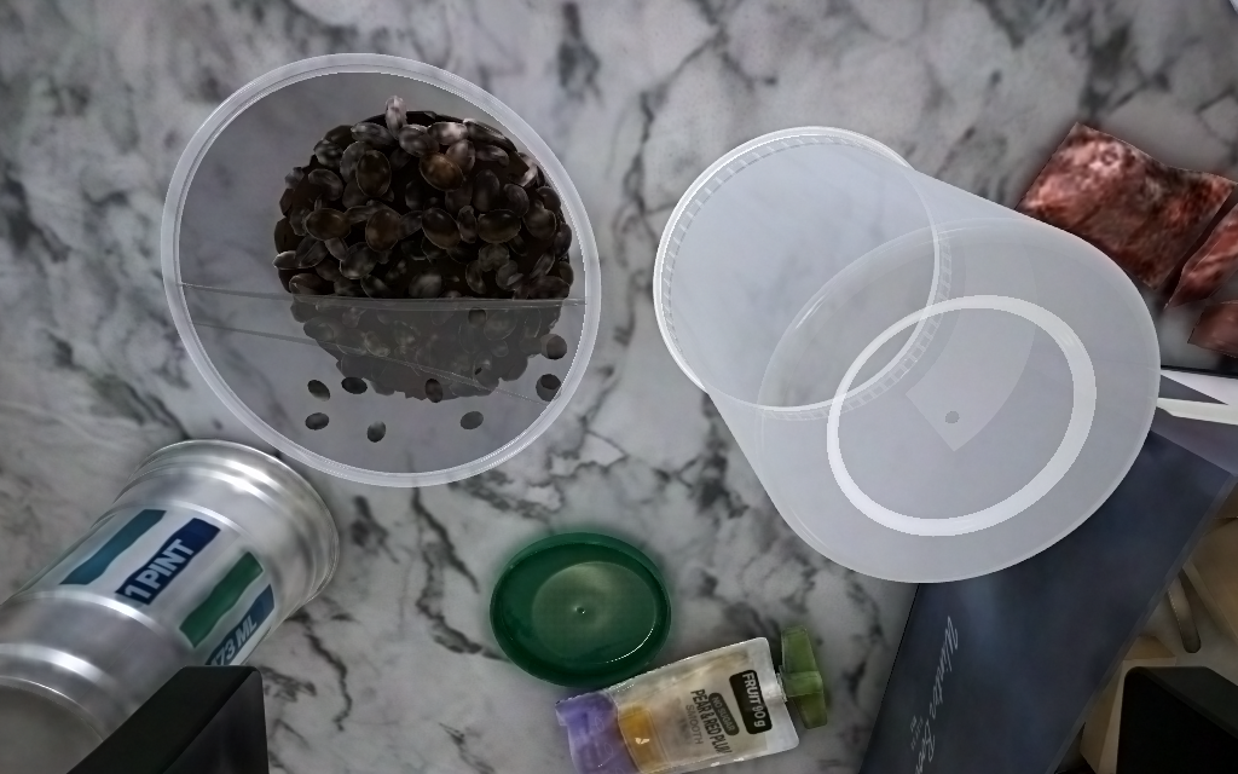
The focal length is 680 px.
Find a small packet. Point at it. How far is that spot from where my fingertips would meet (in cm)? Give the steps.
Where the fingertips would meet: pixel (682, 678), depth ≈ 8.2 cm
Small packet: pixel (713, 685), depth ≈ 32.6 cm
Forward = object depth - fingertip depth = 32.6 - 8.2 = 24.4 cm
Right of the fingertips ≈ 3.8 cm
Down from the fingertips ≈ 10.8 cm
Distance = sqrt(forward^2 + right^2 + down^2) = sqrt(24.4^2 + 3.8^2 + 10.8^2) = 27.0 cm
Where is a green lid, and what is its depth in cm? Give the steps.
Location: (606, 637)
Edge pixels: (489, 610), (670, 610)
Size in pixels = 670 - 489 = 181 px
True size ≈ 8.8 cm
Depth = focal length * true size / size in pixels = 680 * 8.8 / 181 = 33.1 cm
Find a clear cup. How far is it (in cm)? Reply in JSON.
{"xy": [996, 342], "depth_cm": 14.2}
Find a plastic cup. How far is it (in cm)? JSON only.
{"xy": [408, 345], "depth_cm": 16.1}
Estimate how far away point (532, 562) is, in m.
0.320
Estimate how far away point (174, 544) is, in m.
0.248
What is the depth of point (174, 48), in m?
0.245
